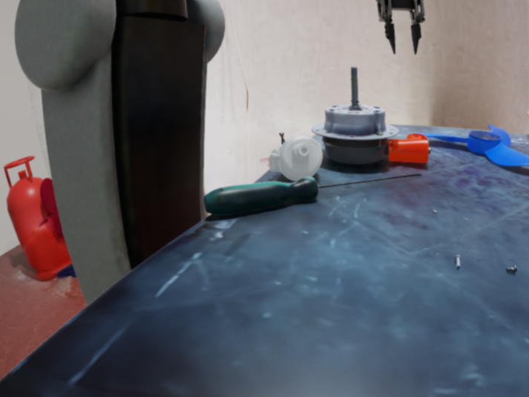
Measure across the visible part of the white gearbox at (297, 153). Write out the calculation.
Real size ≈ 4.2 cm
Edge pixels: (287, 177), (306, 135)
Apparent size = √((306 - 287)² + (177 - 135)²) = 46 px
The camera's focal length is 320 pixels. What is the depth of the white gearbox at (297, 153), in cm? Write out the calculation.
Depth = focal length · real size / apparent size = 320 · 4.2 / 46 = 29.2 cm
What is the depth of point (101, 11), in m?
0.225
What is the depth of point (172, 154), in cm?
39.7
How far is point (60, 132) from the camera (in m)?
0.315
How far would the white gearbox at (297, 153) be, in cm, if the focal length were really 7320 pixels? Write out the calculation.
Depth = focal length · real size / apparent size = 7320 · 4.2 / 46 = 668.3 cm
